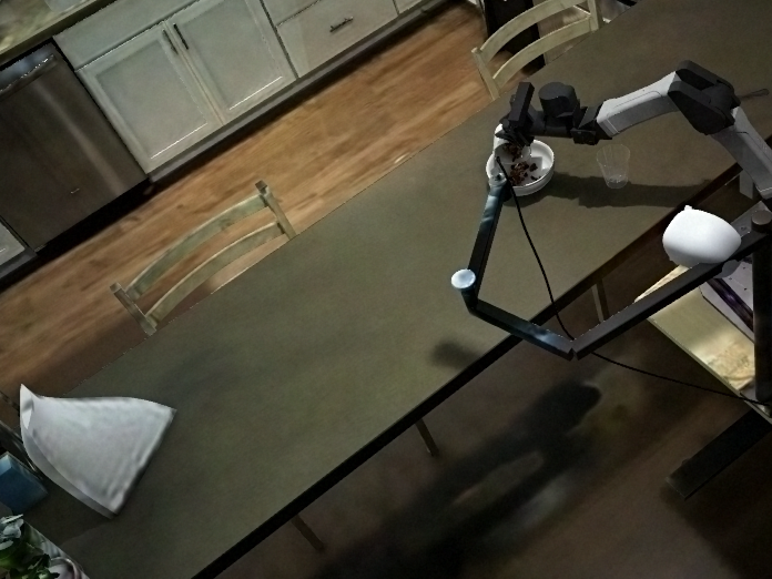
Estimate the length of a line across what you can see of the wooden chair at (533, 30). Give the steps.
Physical size ≈ 14.3 cm
Edges: (522, 13), (547, 50)
Apparent size = sqrt((547 - 522)^2 + (50 - 13)^2) = 45 px
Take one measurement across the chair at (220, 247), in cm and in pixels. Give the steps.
Physical size ≈ 47.3 cm
Edges: (129, 312), (280, 206)
Apparent size = sqrt((280 - 129)^2 + (312 - 206)^2) = 184 px
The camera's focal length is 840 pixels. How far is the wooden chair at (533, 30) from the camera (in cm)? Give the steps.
Distance from the camera = focal length * physical size / apparent size = 840 * 14.3 / 45 = 266.9 cm
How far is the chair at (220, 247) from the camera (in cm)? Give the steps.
Distance from the camera = focal length * physical size / apparent size = 840 * 47.3 / 184 = 215.9 cm
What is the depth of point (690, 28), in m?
2.259
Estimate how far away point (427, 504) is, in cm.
256.7
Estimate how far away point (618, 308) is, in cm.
285.0
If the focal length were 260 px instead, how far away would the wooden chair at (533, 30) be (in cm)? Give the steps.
Distance from the camera = focal length * physical size / apparent size = 260 * 14.3 / 45 = 82.6 cm
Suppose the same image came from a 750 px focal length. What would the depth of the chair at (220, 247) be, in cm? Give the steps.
Distance from the camera = focal length * physical size / apparent size = 750 * 47.3 / 184 = 192.8 cm
